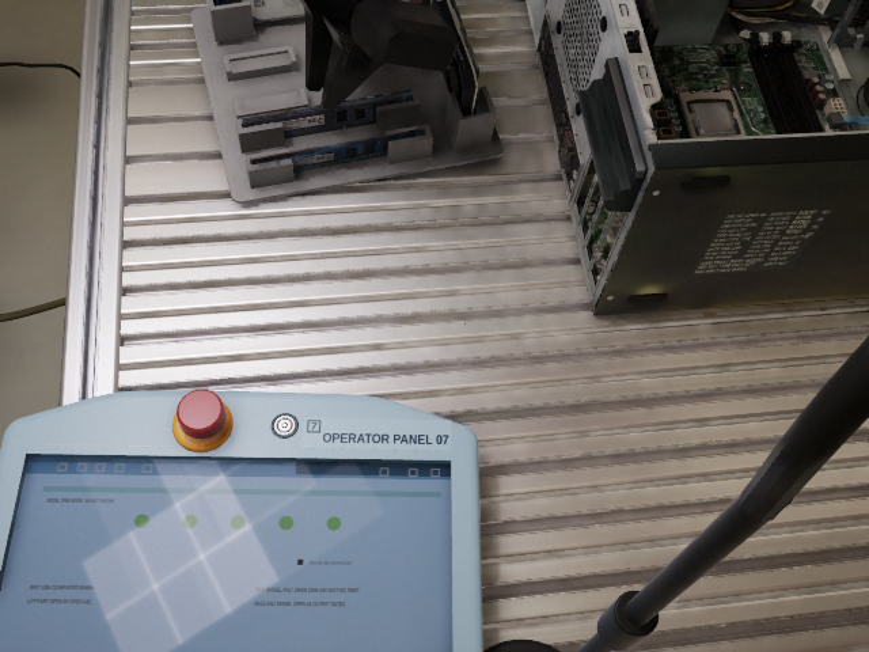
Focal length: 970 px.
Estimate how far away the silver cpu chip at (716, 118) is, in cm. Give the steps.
Actual size ≈ 3.4 cm
Opposite edges: (692, 120), (734, 118)
Size in the image = √((734 − 692)² + (120 − 118)²) = 42 px
Distance = focal length × actual size ÷ size in the image = 970 × 3.4 ÷ 42 = 78.5 cm
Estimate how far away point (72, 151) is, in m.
1.738
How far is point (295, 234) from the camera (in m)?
0.742
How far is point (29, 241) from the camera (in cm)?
164.2
